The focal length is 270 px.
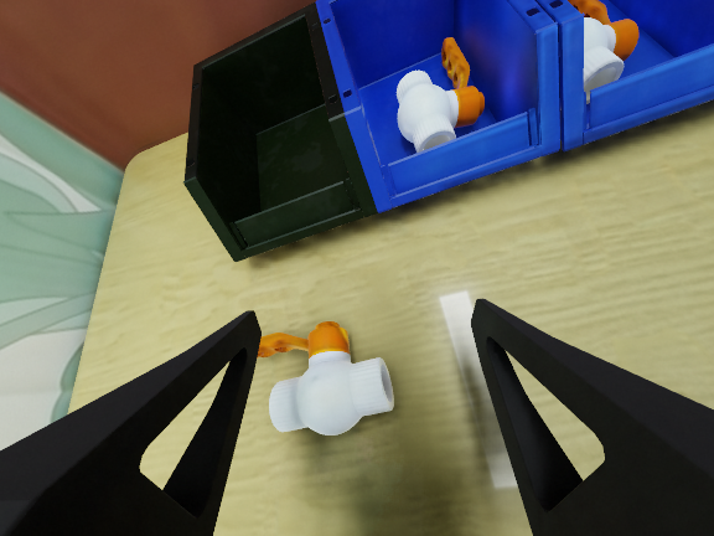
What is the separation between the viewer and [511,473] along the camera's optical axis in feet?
0.486

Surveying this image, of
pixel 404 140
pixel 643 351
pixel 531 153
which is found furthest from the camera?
pixel 404 140

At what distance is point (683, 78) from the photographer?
0.514 ft

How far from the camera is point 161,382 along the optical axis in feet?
0.218

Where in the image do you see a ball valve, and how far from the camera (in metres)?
(417, 94), 0.202 metres

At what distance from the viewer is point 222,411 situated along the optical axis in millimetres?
94

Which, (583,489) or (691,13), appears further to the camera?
(691,13)

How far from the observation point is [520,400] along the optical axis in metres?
0.090

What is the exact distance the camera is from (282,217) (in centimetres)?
20.5

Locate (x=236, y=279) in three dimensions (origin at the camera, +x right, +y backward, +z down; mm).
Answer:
(-110, -248, 10)

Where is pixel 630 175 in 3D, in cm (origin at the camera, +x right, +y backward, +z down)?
(18.1, -18.2, -6.2)

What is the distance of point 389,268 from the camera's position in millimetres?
209

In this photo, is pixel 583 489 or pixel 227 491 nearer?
pixel 583 489

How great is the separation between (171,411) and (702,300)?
0.248 metres

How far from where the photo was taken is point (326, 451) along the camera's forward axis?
178 mm

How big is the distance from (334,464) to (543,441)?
13.6 cm

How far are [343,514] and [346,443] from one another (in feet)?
0.119

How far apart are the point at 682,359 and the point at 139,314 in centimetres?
40.3
